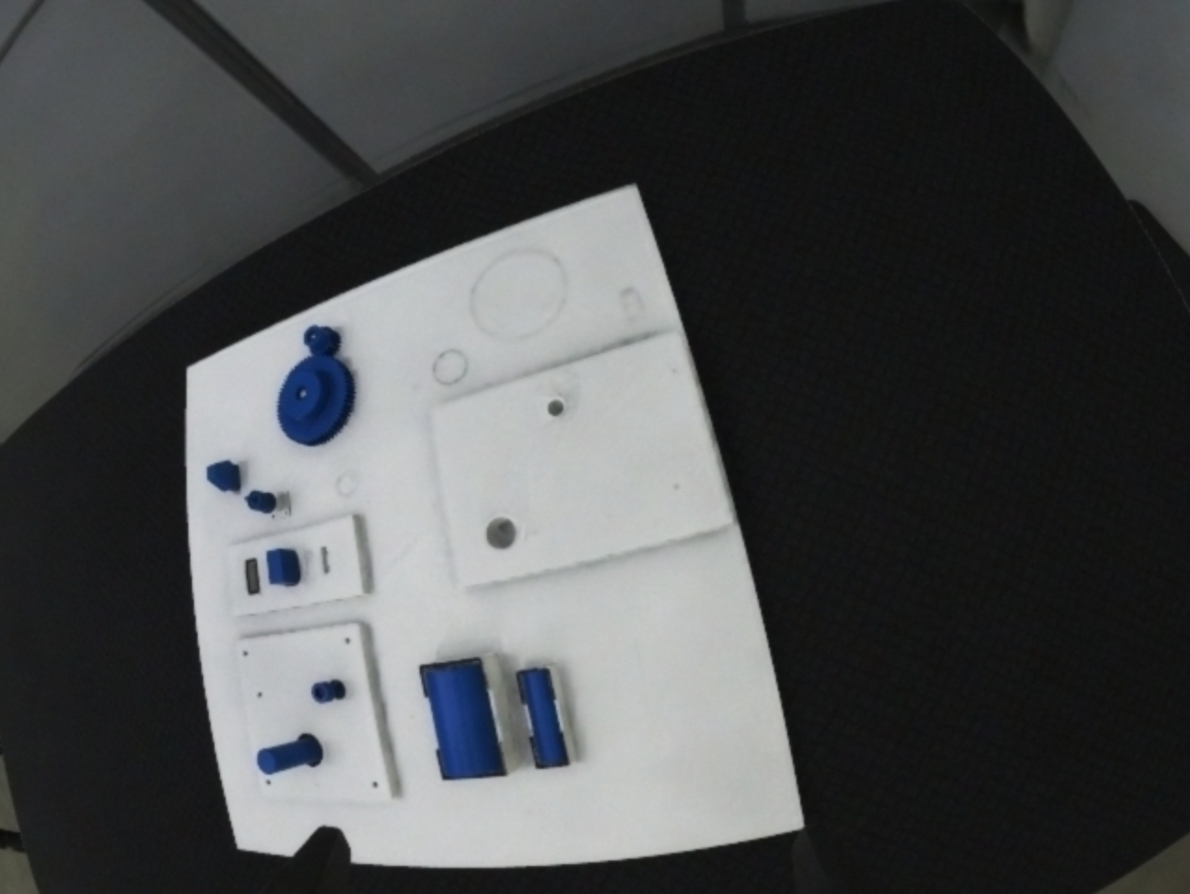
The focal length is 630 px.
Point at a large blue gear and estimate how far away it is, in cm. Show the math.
Position in the image: (334, 381)
Edges: (298, 442), (334, 358)
Size in pixels = √((334 − 298)² + (442 − 358)²) = 91 px
Actual size ≈ 6.0 cm
Distance from the camera = focal length × actual size ÷ size in pixels = 630 × 6.0 ÷ 91 = 41.5 cm
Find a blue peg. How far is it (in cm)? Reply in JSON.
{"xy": [297, 756], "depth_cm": 31.4}
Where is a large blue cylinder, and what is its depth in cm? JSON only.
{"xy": [457, 717], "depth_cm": 29.1}
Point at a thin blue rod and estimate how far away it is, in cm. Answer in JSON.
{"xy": [549, 732], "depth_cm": 29.4}
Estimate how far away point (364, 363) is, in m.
0.402
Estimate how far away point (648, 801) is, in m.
0.283
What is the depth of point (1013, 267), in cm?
29.8
